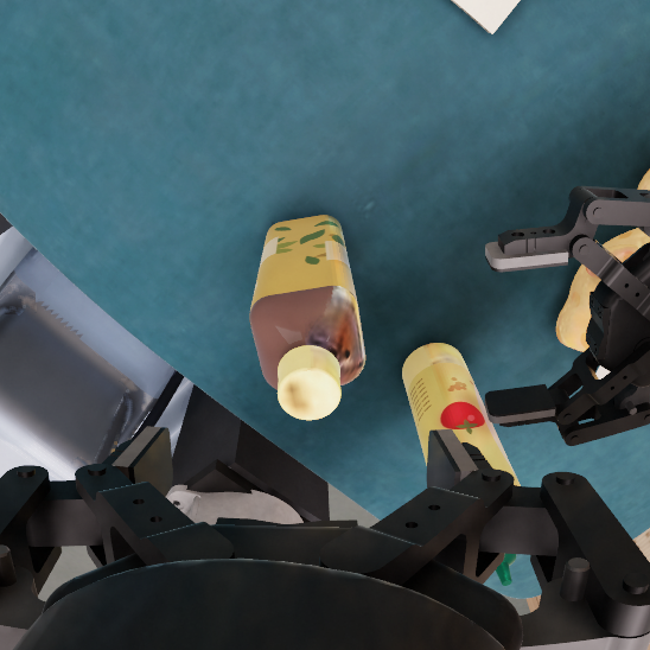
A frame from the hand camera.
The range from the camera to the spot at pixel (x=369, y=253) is 17.2 inches.
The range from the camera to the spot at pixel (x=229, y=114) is 15.0 inches.
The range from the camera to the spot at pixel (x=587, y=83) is 14.7 inches.
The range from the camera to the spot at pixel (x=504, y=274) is 17.8 inches.
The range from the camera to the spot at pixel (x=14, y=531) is 4.1 inches.
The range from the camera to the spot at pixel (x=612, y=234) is 17.2 inches.
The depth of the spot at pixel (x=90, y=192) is 16.0 inches.
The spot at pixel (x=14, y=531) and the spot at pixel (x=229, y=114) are 13.5 inches apart.
